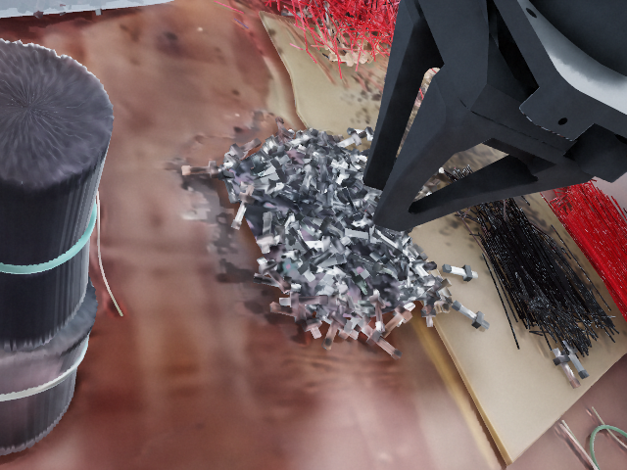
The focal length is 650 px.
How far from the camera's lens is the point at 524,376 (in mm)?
298

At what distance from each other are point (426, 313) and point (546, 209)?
0.465 ft

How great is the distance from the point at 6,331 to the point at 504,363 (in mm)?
221

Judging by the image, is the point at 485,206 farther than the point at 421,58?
Yes

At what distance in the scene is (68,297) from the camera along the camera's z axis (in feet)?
0.504

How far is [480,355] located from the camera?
0.295m

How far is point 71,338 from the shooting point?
160mm

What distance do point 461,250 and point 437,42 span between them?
0.512 feet

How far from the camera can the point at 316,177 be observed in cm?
31.7

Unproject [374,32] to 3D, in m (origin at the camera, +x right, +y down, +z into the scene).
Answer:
(0.039, -0.129, 0.414)

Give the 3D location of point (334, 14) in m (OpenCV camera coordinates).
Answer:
(0.013, -0.134, 0.393)

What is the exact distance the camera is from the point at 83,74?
0.444ft

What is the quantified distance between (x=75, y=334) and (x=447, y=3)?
147mm

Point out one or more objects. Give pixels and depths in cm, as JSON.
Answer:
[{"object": "loose connector", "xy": [477, 323], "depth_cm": 30.1}]

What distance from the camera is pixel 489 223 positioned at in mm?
359

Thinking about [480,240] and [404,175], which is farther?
[480,240]

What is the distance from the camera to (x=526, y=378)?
11.73 inches

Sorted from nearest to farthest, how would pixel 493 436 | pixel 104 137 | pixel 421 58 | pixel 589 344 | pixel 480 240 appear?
pixel 104 137 < pixel 421 58 < pixel 493 436 < pixel 589 344 < pixel 480 240
